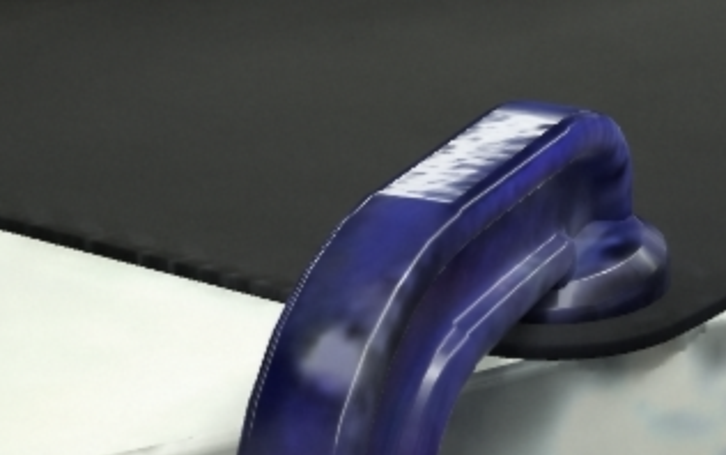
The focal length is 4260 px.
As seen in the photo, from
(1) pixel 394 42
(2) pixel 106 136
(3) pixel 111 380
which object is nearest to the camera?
(3) pixel 111 380

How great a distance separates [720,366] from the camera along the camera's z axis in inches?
22.47

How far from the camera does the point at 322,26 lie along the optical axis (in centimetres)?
68.9

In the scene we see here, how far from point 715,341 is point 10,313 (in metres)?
0.10

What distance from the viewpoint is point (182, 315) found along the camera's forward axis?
573 millimetres

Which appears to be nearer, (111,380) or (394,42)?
(111,380)

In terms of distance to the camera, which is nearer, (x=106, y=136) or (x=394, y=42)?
(x=106, y=136)

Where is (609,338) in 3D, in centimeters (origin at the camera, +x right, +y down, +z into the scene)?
(3.2, 1.5, 55.5)

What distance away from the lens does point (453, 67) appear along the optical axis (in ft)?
2.19

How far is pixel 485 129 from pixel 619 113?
100 mm

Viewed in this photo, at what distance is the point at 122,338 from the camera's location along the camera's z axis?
56.5cm

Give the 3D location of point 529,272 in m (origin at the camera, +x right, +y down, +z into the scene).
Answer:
(0.021, 0.006, 0.549)

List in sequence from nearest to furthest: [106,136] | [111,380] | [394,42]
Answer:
[111,380], [106,136], [394,42]

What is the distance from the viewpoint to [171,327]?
569mm

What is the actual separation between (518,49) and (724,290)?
11.3 centimetres

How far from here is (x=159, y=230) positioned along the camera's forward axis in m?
0.60

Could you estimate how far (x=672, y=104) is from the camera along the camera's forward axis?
2.122ft

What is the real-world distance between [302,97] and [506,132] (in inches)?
4.44

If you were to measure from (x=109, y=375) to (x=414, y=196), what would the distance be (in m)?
0.05

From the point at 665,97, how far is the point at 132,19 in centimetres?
9.6

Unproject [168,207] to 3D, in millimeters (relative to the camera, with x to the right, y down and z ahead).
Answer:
(-28, -3, 608)

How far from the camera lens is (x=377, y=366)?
51.0cm
